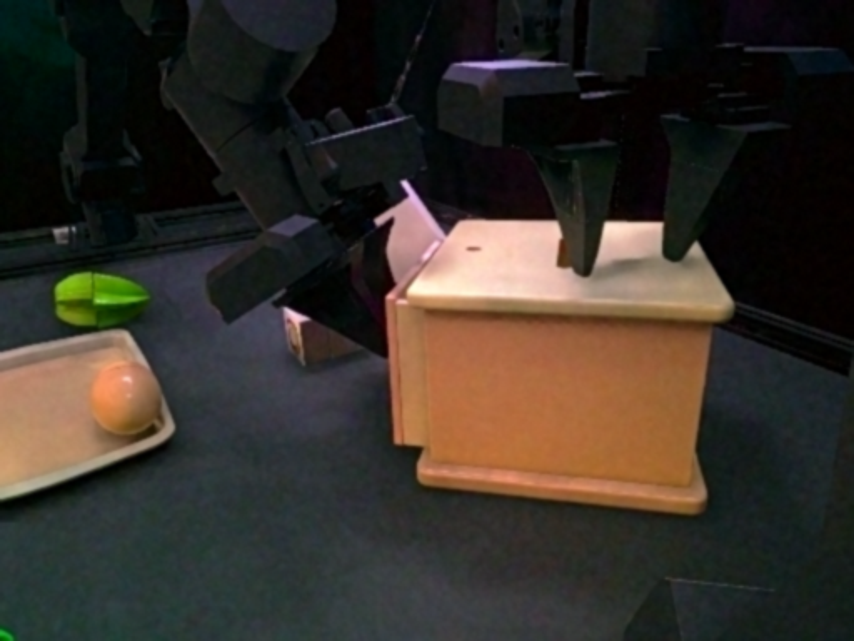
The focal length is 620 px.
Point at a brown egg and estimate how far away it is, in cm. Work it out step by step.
Pixel: (132, 406)
Opposite edges: (125, 367), (125, 433)
Span in pixels = 433 - 367 = 66 px
True span ~ 4.1 cm
Depth = focal length * true span / span in pixels = 620 * 4.1 / 66 = 38.5 cm
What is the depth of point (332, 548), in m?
0.303
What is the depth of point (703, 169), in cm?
30.2
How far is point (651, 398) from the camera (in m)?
0.301
